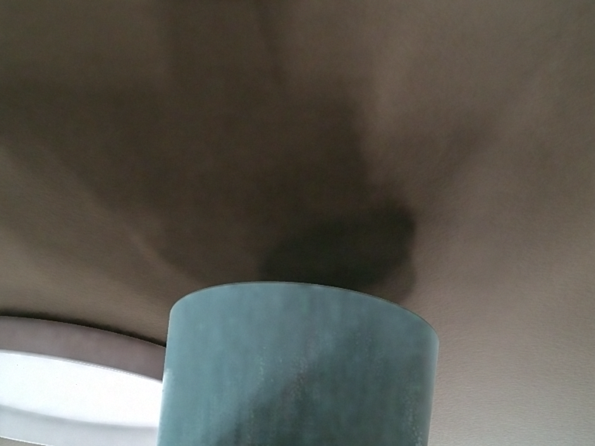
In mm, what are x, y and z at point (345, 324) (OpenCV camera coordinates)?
(11, 23, 125)

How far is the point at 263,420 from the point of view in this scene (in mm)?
116

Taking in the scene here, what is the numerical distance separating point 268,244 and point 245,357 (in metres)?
0.042

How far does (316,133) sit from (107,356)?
0.447 ft

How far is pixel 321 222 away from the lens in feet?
0.480

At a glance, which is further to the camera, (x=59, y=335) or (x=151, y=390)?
(x=151, y=390)

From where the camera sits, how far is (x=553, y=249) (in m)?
0.149

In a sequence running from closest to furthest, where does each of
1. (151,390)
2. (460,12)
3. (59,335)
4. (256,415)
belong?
(460,12) < (256,415) < (59,335) < (151,390)

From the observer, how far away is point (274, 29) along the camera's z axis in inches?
3.81

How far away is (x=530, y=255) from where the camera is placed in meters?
0.152

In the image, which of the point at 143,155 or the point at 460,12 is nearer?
the point at 460,12

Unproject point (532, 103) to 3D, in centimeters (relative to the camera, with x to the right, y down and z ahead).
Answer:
(4.5, -2.3, 10.6)

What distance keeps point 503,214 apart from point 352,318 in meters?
0.047

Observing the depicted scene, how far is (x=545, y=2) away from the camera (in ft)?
0.291

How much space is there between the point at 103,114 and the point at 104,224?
4.5 centimetres

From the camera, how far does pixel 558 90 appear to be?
10.3 centimetres

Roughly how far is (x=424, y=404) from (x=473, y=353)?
9.0cm

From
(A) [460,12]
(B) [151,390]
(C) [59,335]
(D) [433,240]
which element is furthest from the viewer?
(B) [151,390]

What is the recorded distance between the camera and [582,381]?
0.762 feet

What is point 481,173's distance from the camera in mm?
125

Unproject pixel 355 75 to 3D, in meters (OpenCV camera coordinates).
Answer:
(0.011, -0.028, 0.104)

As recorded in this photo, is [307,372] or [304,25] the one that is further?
[307,372]
